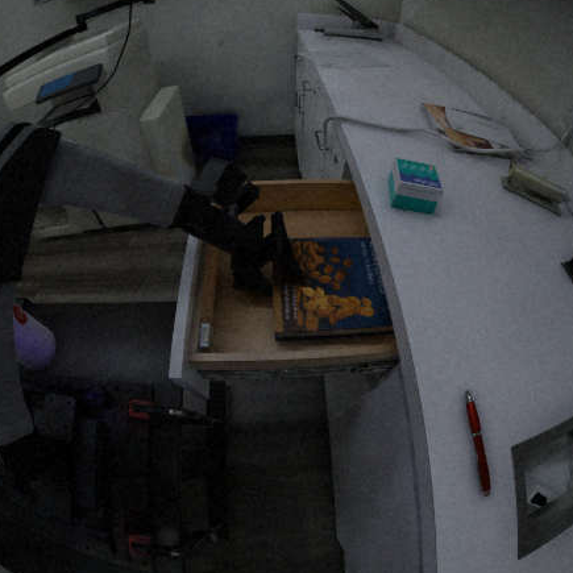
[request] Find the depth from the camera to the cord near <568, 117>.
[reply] The camera sees the cord near <568, 117> at a depth of 422mm.
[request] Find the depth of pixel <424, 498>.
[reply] The camera sees pixel <424, 498> at a depth of 258mm.
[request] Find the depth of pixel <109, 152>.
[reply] The camera sees pixel <109, 152> at a depth of 1109mm.
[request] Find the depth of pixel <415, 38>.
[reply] The camera sees pixel <415, 38> at a depth of 1047mm.
